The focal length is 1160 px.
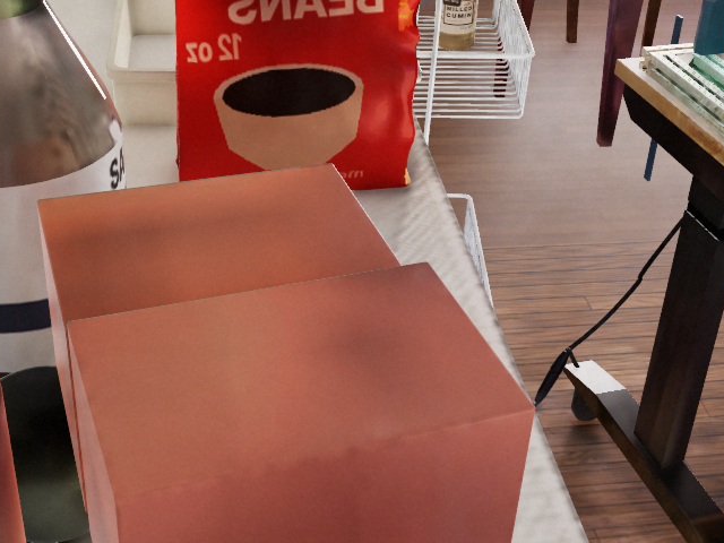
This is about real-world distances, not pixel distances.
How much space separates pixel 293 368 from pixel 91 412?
1.93 inches

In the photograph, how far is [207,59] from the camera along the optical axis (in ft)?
2.077

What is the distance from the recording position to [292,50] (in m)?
0.638

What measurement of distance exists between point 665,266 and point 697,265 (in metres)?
1.081

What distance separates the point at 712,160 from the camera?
69.17 inches

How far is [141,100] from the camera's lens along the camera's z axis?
722mm

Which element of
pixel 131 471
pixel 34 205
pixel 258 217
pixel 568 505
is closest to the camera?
pixel 131 471

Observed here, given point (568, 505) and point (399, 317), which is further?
point (568, 505)

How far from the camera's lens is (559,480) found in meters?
0.493

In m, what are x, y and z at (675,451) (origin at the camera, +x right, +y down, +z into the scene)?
(0.558, 0.320, 2.053)

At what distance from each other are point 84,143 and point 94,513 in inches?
7.46

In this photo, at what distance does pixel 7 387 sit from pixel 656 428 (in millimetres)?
1757

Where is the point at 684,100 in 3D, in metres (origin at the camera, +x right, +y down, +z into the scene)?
(0.508, -0.270, 1.818)

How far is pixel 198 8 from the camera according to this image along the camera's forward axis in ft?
2.047

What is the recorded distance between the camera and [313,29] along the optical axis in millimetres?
637

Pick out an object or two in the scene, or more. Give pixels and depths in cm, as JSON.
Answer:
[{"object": "white wire rack", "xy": [508, 37], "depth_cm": 120.2}]

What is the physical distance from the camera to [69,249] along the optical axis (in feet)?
1.140

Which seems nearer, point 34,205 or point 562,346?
point 34,205
